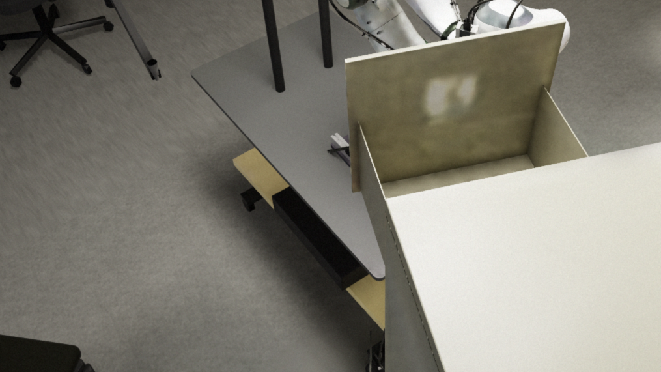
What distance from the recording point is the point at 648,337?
2.299ft

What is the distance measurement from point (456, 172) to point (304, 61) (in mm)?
1310

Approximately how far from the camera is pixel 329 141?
7.268 feet

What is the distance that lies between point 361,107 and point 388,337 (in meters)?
0.363

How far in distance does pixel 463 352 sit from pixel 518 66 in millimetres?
582

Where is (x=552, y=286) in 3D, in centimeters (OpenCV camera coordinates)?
(23.7, 10.7, 74.5)

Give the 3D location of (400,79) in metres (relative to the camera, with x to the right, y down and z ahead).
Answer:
(0.110, -0.167, 1.095)

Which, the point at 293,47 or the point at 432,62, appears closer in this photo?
the point at 432,62

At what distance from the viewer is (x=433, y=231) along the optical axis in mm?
802

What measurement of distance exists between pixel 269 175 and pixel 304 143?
0.763 metres

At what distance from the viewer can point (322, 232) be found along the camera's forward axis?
103.52 inches

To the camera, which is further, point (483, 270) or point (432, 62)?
point (432, 62)

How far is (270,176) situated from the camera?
2948 millimetres

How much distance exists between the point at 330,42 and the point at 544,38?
1.343m

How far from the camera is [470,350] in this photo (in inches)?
27.71

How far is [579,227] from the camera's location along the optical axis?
793mm

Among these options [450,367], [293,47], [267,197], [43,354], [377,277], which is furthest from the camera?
[267,197]

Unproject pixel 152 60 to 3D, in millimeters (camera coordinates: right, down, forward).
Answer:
(-370, -260, 1455)

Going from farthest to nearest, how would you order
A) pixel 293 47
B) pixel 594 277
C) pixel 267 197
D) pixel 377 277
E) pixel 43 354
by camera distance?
pixel 267 197
pixel 293 47
pixel 43 354
pixel 377 277
pixel 594 277

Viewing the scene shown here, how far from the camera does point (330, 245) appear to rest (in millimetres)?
2590

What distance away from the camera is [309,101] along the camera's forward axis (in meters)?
2.343

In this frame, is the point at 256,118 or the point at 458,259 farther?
the point at 256,118

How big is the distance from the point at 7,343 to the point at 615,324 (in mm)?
1934
